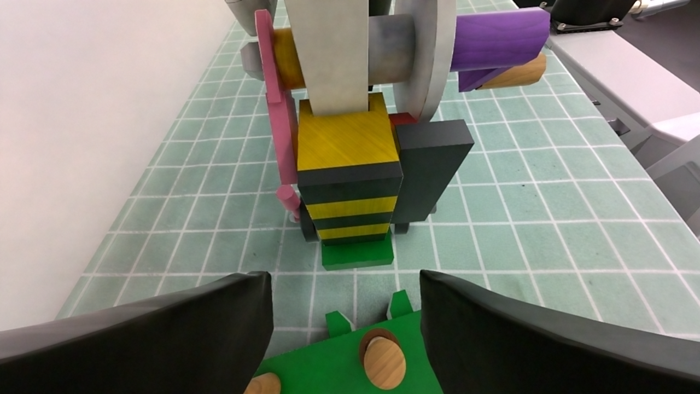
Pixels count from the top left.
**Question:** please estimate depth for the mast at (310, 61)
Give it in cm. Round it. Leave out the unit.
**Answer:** 7

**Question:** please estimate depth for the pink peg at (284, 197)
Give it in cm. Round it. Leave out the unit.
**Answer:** 18

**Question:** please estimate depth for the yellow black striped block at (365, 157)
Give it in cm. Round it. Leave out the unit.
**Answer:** 7

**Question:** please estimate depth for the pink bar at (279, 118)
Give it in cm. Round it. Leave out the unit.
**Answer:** 8

